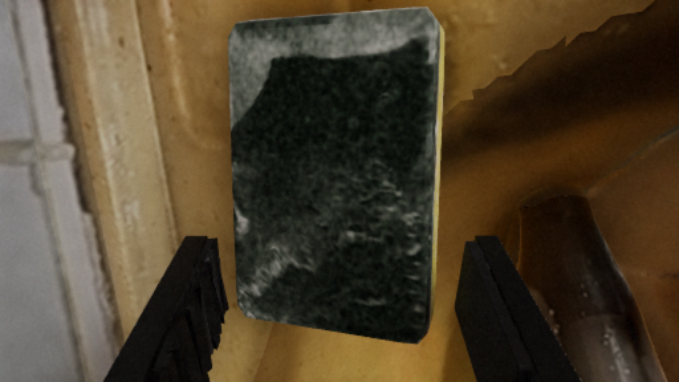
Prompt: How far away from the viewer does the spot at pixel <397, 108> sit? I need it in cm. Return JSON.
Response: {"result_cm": 12.9}

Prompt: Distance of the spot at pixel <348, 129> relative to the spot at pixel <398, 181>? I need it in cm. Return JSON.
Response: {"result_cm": 2.2}

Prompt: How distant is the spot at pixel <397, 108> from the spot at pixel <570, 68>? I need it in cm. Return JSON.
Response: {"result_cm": 6.7}

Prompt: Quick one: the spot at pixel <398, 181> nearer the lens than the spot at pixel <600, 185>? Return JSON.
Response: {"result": true}

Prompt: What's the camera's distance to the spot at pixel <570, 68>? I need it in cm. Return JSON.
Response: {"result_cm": 15.1}

